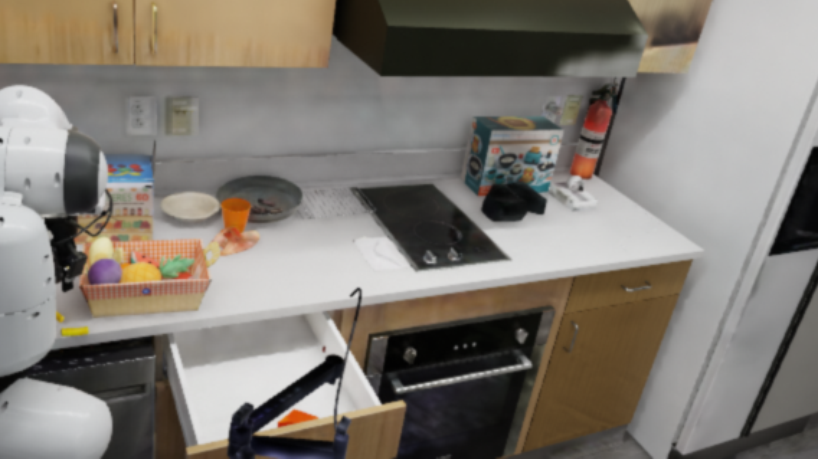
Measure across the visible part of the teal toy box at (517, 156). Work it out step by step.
Actual size ≈ 31.5 cm
Edge pixels: (465, 156), (556, 156)
Size in pixels = 556 - 465 = 91 px
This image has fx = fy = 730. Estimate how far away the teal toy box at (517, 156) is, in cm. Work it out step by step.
Distance from the camera = focal length × actual size / size in pixels = 730 × 31.5 / 91 = 252.7 cm
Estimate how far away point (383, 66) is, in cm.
157.8
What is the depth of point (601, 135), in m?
2.634
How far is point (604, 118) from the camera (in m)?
2.601
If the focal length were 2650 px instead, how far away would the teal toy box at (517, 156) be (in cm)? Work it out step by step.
Distance from the camera = focal length × actual size / size in pixels = 2650 × 31.5 / 91 = 917.3 cm
